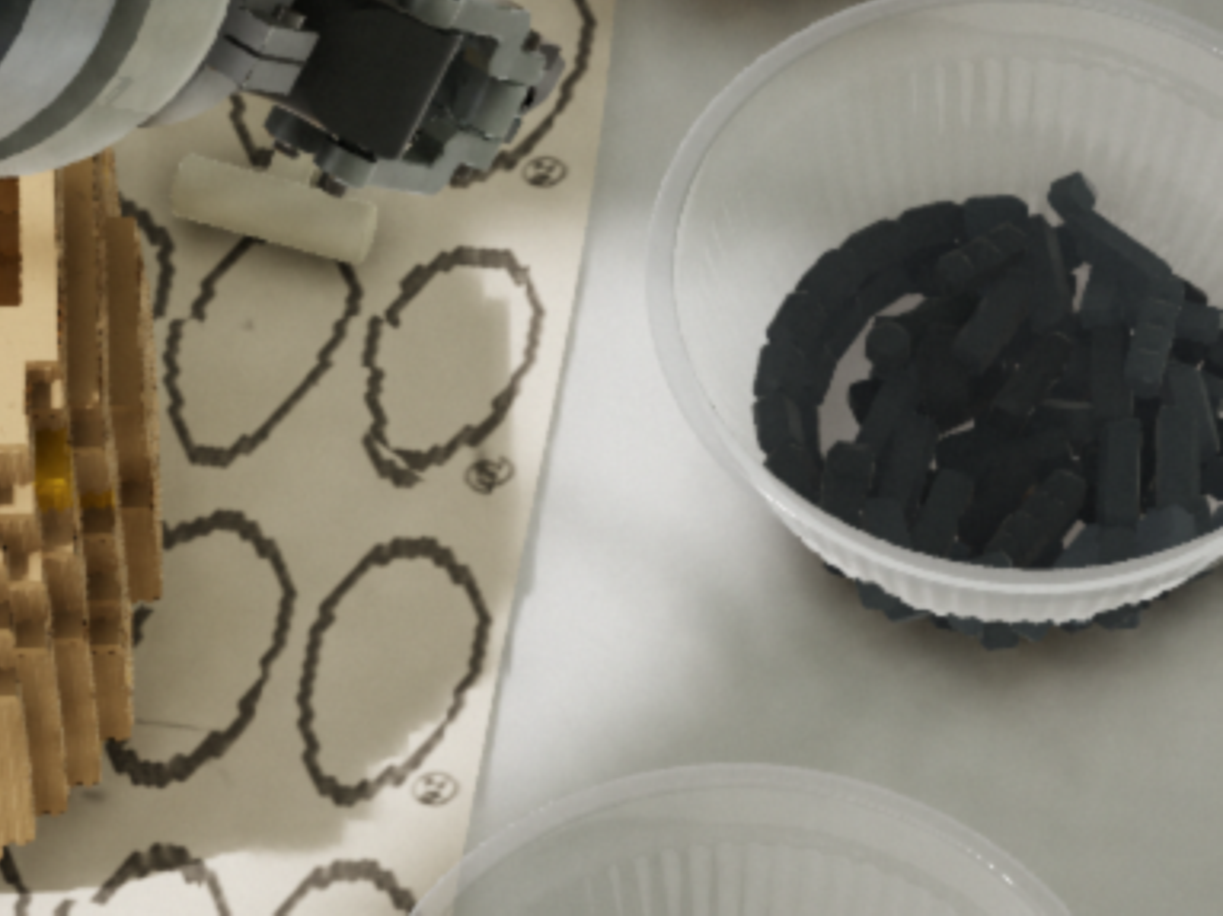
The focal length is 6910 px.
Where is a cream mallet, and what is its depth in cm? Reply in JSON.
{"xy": [263, 212], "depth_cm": 142.2}
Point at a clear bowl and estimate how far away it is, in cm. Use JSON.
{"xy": [732, 244], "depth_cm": 139.2}
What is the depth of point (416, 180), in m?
1.195
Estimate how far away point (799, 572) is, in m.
1.385
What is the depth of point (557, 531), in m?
1.392
